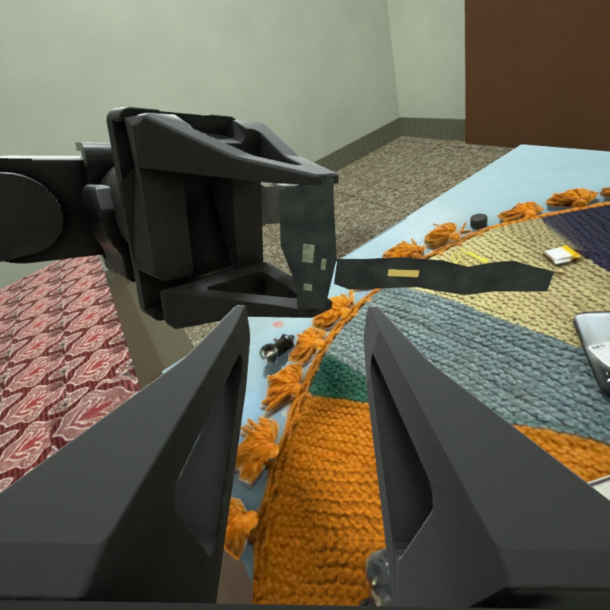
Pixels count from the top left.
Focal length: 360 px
sensor-to-black phone component near (315, 264) distance: 13.8cm
sensor-to-small shiny elbow cylinder near (276, 351) distance: 29.6cm
sensor-to-spot at pixel (293, 440) distance: 23.7cm
